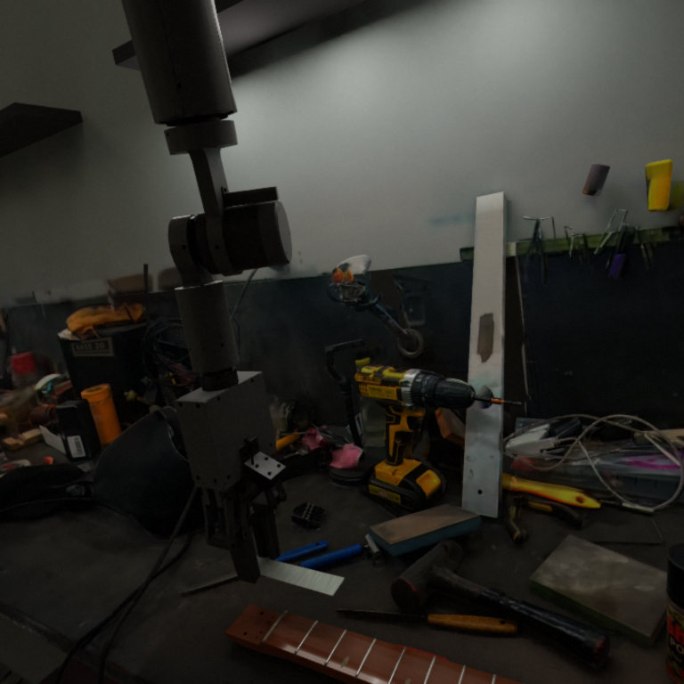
Q: What is the Euclidean distance between the yellow cordless drill at pixel (410, 488) and the orange handled fret file at pixel (492, 625)? Answer in a sentence.
A: The yellow cordless drill at pixel (410, 488) and the orange handled fret file at pixel (492, 625) sit about 23.6 centimeters from each other.
Q: Give the 3D distance separating the spot at pixel (205, 248) and the mallet at pixel (423, 580). Reply in plain English.
A: Straight-line distance, the spot at pixel (205, 248) to the mallet at pixel (423, 580): 41.3 centimeters.
Q: How far back from the lens is the orange handled fret file at pixel (492, 625)? Answer in a sentence.
A: The orange handled fret file at pixel (492, 625) has a depth from the camera of 48.0 centimeters.
Q: For this photo, is the metal ruler at pixel (486, 379) or the mallet at pixel (423, 580) closer to the camera? Answer in a sentence.
A: Of the mallet at pixel (423, 580) and the metal ruler at pixel (486, 379), the one nearer the lens is the mallet.
Q: which one closer to camera, the dark cable at pixel (127, 613) or the yellow cordless drill at pixel (410, 488)? Answer in a sentence.
A: Checking the dark cable at pixel (127, 613) against the yellow cordless drill at pixel (410, 488), the one with less depth is the dark cable.
Q: I'm trying to figure out if the spot at pixel (260, 526) or the spot at pixel (20, 109) is closer to the camera. Which? Answer in a sentence.
A: In this photo, of the spot at pixel (260, 526) and the spot at pixel (20, 109), the one closer to the camera is the spot at pixel (260, 526).
Q: camera to the spot at pixel (588, 603) distance pls
Answer in a sentence.
A: The spot at pixel (588, 603) lies at roughly 48.2 centimeters from the camera.
